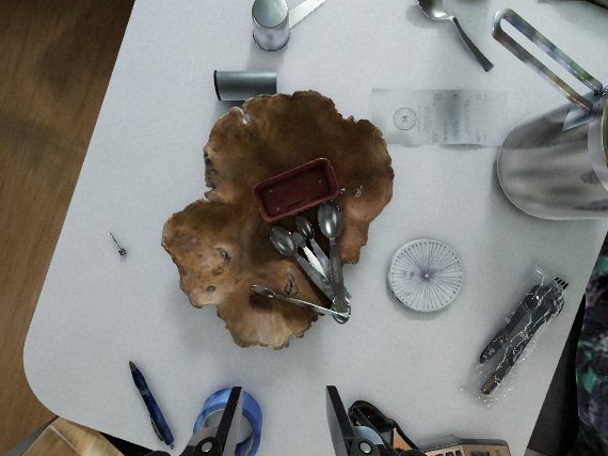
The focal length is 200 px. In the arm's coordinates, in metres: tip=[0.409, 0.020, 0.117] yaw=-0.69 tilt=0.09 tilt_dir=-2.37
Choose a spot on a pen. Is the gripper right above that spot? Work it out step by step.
Pen: pixel (162, 426)
Where the gripper would land: (284, 315)
Offset right in the image: about -0.176 m
Offset up in the image: about -0.174 m
Image right, in the arm's axes = (cos(yaw), sin(yaw)) = (cos(-0.69), sin(-0.69)) = (0.771, -0.637)
Image up, in the arm's axes = (-sin(yaw), cos(yaw)) = (0.637, 0.771)
Move = offset right * image right + offset up * image up = -0.176 * (0.771, -0.637) + (-0.174) * (0.637, 0.771) = (-0.247, -0.022) m
Goal = tip + move = (0.409, 0.020) + (-0.247, -0.022) = (0.162, -0.002) m
Distance to move = sqrt((-0.247)^2 + (-0.022)^2) = 0.248 m
Lined up (within 0.02 m)? 0.248 >= 0.02, so no
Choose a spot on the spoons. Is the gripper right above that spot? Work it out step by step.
Spoons: pixel (330, 278)
Where the gripper would land: (284, 315)
Offset right in the image: about 0.056 m
Offset up in the image: about 0.051 m
Image right, in the arm's axes = (cos(yaw), sin(yaw)) = (cos(-0.69), sin(-0.69)) = (0.771, -0.637)
Image up, in the arm's axes = (-sin(yaw), cos(yaw)) = (0.637, 0.771)
Move = offset right * image right + offset up * image up = 0.056 * (0.771, -0.637) + 0.051 * (0.637, 0.771) = (0.076, 0.004) m
Goal = tip + move = (0.409, 0.020) + (0.076, 0.004) = (0.485, 0.024) m
Distance to move = sqrt(0.076^2 + 0.004^2) = 0.076 m
Lined up (within 0.02 m)? 0.076 >= 0.02, so no
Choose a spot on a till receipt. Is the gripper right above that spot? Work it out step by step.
Till receipt: pixel (444, 110)
Where the gripper would land: (284, 315)
Offset right in the image: about 0.229 m
Offset up in the image: about 0.284 m
Image right, in the arm's axes = (cos(yaw), sin(yaw)) = (cos(-0.69), sin(-0.69)) = (0.771, -0.637)
Image up, in the arm's axes = (-sin(yaw), cos(yaw)) = (0.637, 0.771)
Move = offset right * image right + offset up * image up = 0.229 * (0.771, -0.637) + 0.284 * (0.637, 0.771) = (0.357, 0.073) m
Goal = tip + move = (0.409, 0.020) + (0.357, 0.073) = (0.766, 0.093) m
Distance to move = sqrt(0.357^2 + 0.073^2) = 0.364 m
Lined up (within 0.02 m)? 0.364 >= 0.02, so no
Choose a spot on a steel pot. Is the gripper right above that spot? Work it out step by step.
Steel pot: pixel (544, 179)
Where the gripper would land: (284, 315)
Offset right in the image: about 0.306 m
Offset up in the image: about 0.172 m
Image right, in the arm's axes = (cos(yaw), sin(yaw)) = (cos(-0.69), sin(-0.69)) = (0.771, -0.637)
Image up, in the arm's axes = (-sin(yaw), cos(yaw)) = (0.637, 0.771)
Move = offset right * image right + offset up * image up = 0.306 * (0.771, -0.637) + 0.172 * (0.637, 0.771) = (0.345, -0.062) m
Goal = tip + move = (0.409, 0.020) + (0.345, -0.062) = (0.754, -0.042) m
Distance to move = sqrt(0.345^2 + (-0.062)^2) = 0.351 m
Lined up (within 0.02 m)? 0.351 >= 0.02, so no
